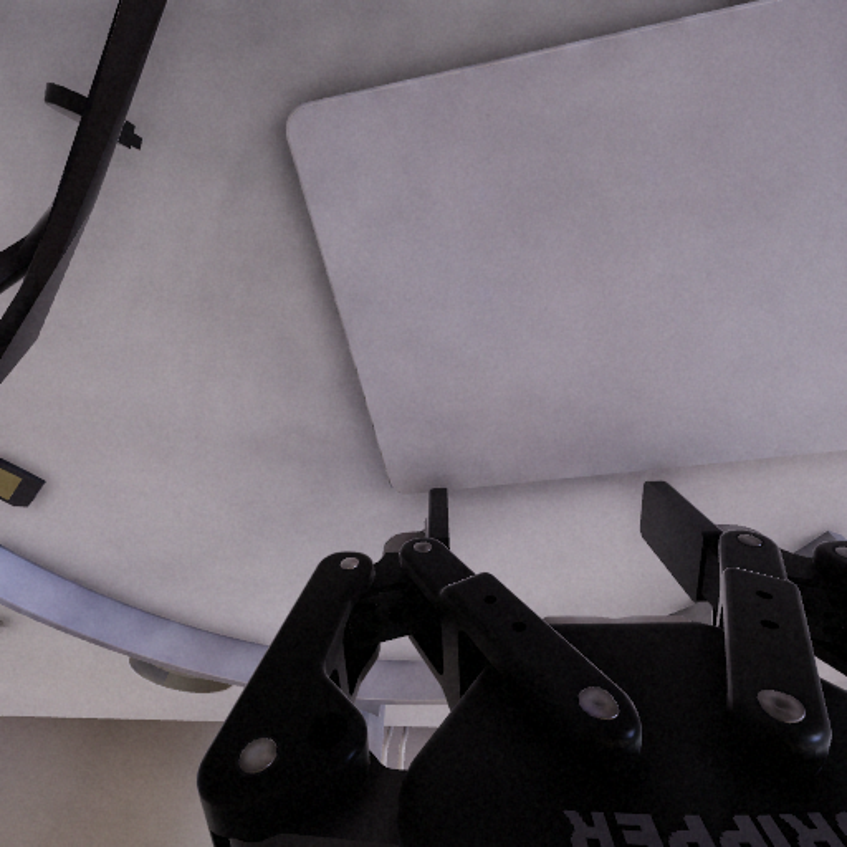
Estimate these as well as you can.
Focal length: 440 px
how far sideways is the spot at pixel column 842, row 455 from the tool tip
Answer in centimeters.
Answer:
My estimate is 10.9cm to the right.
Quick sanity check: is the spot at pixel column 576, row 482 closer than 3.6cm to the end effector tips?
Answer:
Yes
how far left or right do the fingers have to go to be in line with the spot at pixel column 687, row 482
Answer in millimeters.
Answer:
58mm to the right or so.
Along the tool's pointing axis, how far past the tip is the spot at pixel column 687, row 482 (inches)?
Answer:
Approximately 0.4in.
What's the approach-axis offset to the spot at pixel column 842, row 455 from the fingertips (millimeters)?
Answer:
That'd be 6mm.
